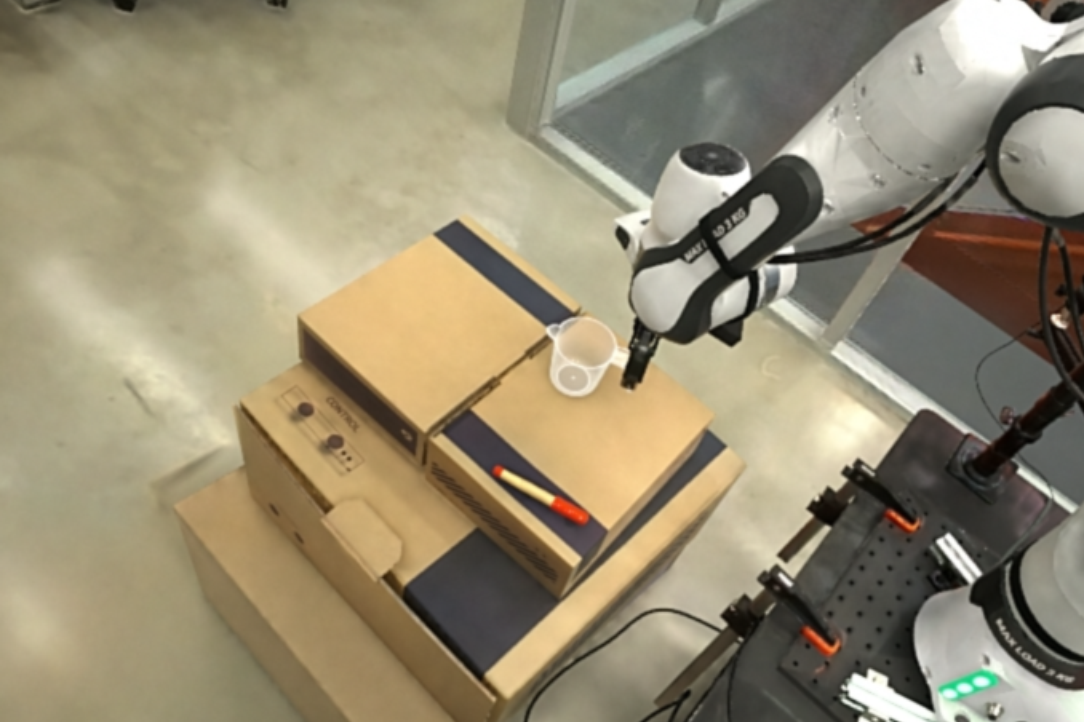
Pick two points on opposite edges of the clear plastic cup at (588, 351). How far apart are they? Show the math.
Actual span: about 9.9 cm
Edges: (586, 317), (591, 391)
Span in the image = sqrt((591 - 586)^2 + (391 - 317)^2) = 74 px
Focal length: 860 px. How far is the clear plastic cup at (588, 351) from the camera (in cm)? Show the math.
Distance = focal length * actual span / span in the image = 860 * 9.9 / 74 = 115.1 cm
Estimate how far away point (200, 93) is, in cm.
238.7
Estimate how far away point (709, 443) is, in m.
1.318
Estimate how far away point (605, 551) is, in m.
1.173
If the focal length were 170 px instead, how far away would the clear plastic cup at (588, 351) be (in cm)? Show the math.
Distance = focal length * actual span / span in the image = 170 * 9.9 / 74 = 22.7 cm
